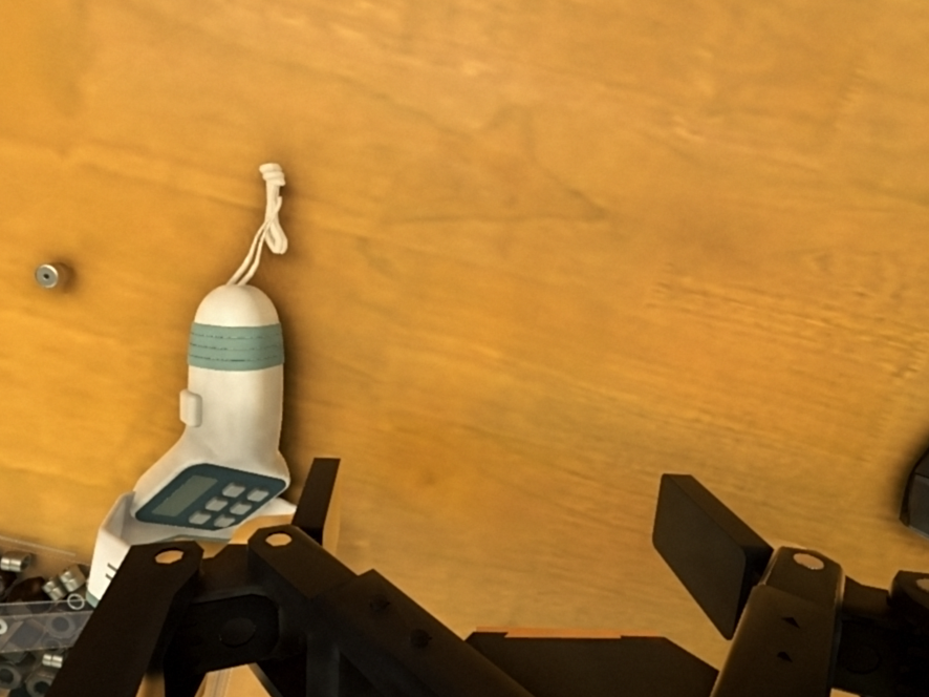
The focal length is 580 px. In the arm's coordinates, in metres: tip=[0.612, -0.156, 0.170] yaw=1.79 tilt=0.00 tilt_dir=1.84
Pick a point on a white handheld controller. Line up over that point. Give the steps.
White handheld controller: at (242, 406)
Spot straight below the gripper: (454, 369)
Error right in the picture ≈ -0.091 m
Error up in the picture ≈ -0.007 m
Picture right, in the arm's axes = (cos(yaw), sin(yaw)) = (cos(1.79), sin(1.79)) = (-0.217, 0.976)
Picture up, in the arm's axes = (-sin(yaw), cos(yaw)) = (-0.976, -0.217)
Move = error right · picture right + error up · picture up = -0.091 · (-0.217, 0.976) + (-0.007) · (-0.976, -0.217) = (0.027, -0.087) m
Target = tip + move = (0.612, -0.156) + (0.027, -0.087) = (0.639, -0.243) m
Length of the move = √(0.027² + (-0.087)²) = 0.091 m
Lined up before moving (within 0.02 m)? 0.091 ≥ 0.02, so no
